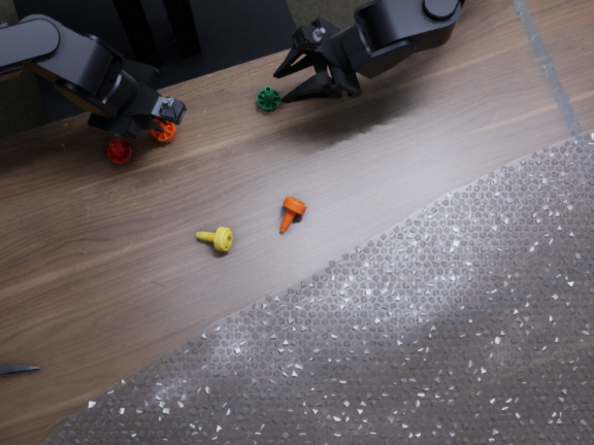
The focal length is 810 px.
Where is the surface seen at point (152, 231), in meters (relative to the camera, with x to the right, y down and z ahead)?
(-0.205, 0.012, 1.155)

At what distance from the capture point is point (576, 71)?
1.224 metres

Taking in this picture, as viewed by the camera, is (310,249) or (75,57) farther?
(310,249)

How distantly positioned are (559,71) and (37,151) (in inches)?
31.04

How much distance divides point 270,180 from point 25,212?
0.350 meters

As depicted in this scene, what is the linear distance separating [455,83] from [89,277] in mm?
607

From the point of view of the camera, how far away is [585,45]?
1235 mm

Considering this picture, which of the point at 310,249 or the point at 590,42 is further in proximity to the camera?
the point at 590,42

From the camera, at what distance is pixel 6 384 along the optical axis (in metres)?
1.101

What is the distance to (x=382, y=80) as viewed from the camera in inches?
47.88

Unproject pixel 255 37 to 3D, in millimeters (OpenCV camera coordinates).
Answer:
(-98, -435, 1901)

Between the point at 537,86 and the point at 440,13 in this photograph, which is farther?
the point at 537,86

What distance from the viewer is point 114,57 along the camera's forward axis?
3.363 ft

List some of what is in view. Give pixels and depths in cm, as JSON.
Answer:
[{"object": "orange toy", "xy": [293, 209], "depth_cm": 113.2}, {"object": "yellow toy", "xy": [221, 236], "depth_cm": 111.8}]

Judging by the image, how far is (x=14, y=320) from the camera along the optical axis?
112.2 centimetres

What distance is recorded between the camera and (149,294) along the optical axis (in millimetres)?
1133

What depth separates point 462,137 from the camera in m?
1.195

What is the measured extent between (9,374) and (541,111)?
84.8cm
